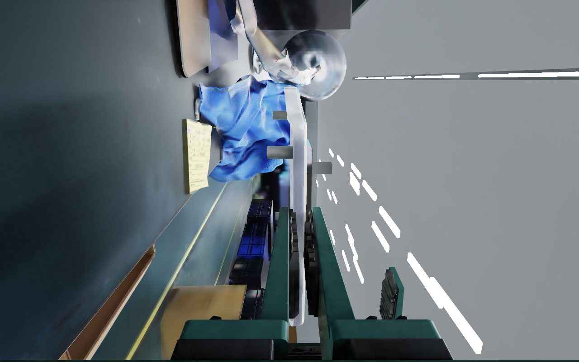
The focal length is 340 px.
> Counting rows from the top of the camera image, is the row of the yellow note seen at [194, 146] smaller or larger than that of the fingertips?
smaller
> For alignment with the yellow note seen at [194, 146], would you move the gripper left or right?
left
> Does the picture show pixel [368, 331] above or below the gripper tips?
below
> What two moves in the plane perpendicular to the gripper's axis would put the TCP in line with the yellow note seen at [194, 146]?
left: 14.7 centimeters, down: 6.5 centimeters
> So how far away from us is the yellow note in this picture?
around 50.2 centimeters
